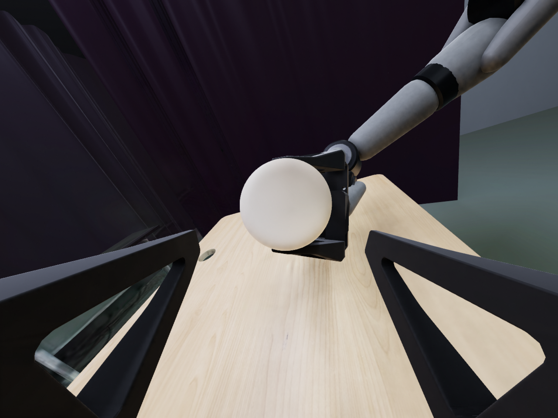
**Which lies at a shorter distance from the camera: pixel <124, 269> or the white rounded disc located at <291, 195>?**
pixel <124, 269>

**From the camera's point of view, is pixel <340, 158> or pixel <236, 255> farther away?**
pixel <236, 255>

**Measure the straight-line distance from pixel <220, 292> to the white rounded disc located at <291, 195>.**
29.7 cm

